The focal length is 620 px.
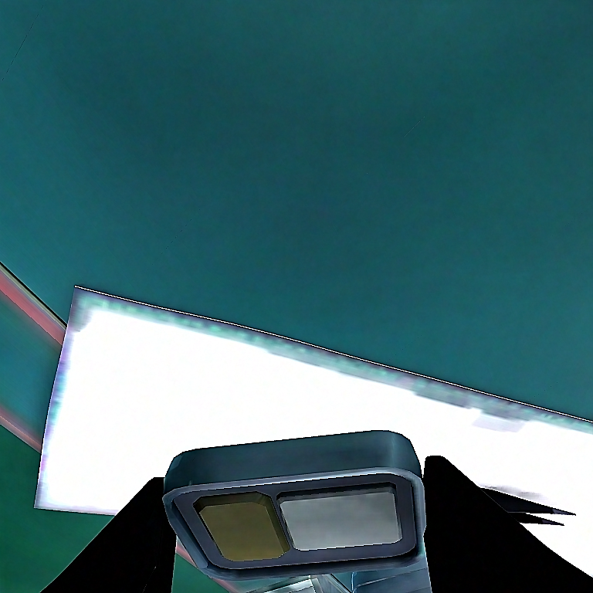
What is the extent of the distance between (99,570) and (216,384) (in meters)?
0.098

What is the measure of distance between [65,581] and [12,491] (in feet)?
0.524

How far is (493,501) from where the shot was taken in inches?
3.49

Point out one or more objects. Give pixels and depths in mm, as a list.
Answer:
- black tweezers (520, 509): 211 mm
- grey rounded rectangular case (367, 479): 101 mm

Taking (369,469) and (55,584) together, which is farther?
(369,469)

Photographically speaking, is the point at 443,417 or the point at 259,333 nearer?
the point at 259,333

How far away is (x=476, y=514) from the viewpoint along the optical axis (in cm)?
8.4

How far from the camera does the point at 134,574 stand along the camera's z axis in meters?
0.085

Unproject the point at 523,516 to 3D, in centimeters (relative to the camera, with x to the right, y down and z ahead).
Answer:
(8.0, 7.7, 21.8)

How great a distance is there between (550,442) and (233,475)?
0.137 m

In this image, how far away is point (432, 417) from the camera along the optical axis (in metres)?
0.189

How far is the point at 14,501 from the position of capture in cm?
21.9

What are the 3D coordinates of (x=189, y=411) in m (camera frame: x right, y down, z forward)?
(-0.031, 0.034, 0.182)

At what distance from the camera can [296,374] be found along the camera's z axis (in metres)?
0.175

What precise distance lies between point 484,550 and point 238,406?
11.2cm

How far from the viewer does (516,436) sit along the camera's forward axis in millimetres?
196

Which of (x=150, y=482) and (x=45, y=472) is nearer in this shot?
(x=150, y=482)

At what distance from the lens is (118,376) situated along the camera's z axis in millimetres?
171
